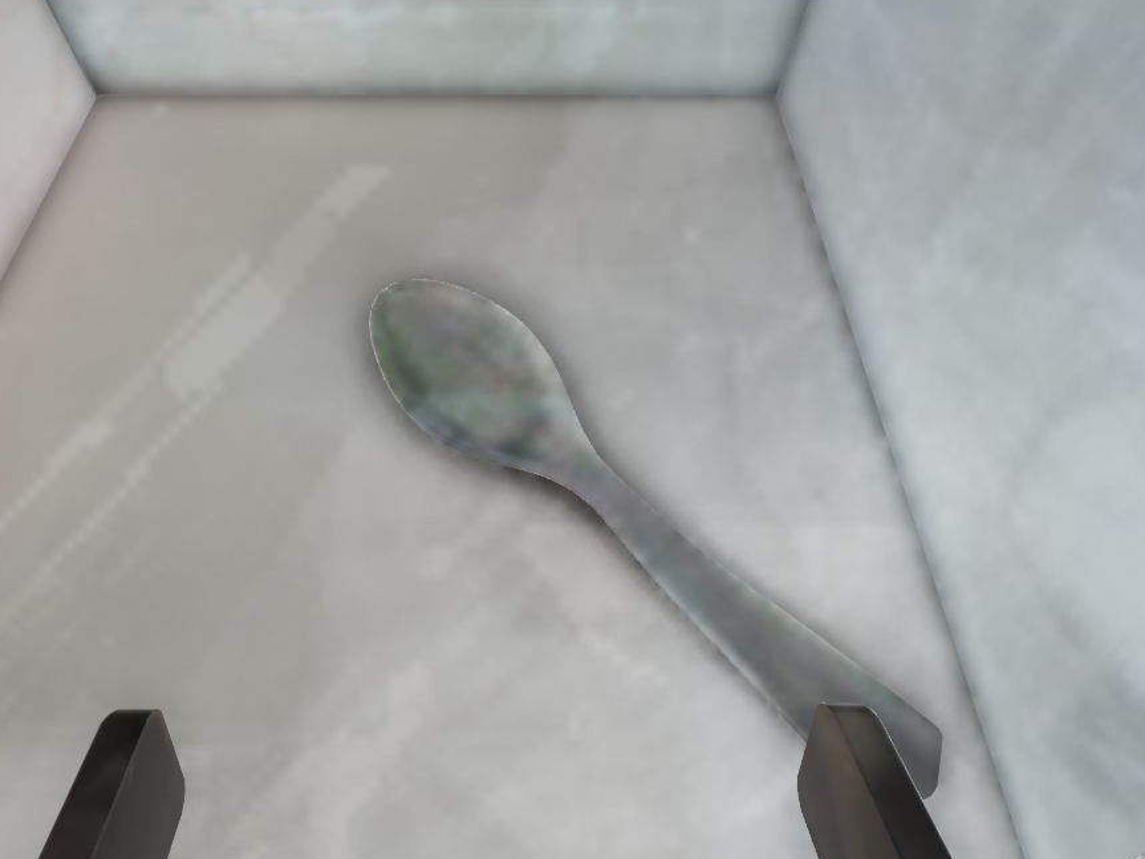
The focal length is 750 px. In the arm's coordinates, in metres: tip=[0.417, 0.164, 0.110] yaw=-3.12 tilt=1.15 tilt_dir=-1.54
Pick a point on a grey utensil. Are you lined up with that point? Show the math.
Grey utensil: pixel (508, 373)
Spot straight below the gripper: (490, 710)
Error right in the picture ≈ 0.006 m
Error up in the picture ≈ 0.077 m
Picture right, in the arm's axes = (cos(yaw), sin(yaw)) = (cos(-3.12), sin(-3.12)) = (-1.000, -0.022)
Picture up, in the arm's axes = (-sin(yaw), cos(yaw)) = (0.022, -1.000)
Move = error right × picture right + error up × picture up = 0.006 × (-1.000, -0.022) + 0.077 × (0.022, -1.000) = (-0.004, -0.077) m
Target = tip + move = (0.417, 0.164) + (-0.004, -0.077) = (0.413, 0.087) m
Length of the move = √((-0.004)² + (-0.077)²) = 0.077 m
Lined up (within 0.02 m)? 0.077 ≥ 0.02, so no
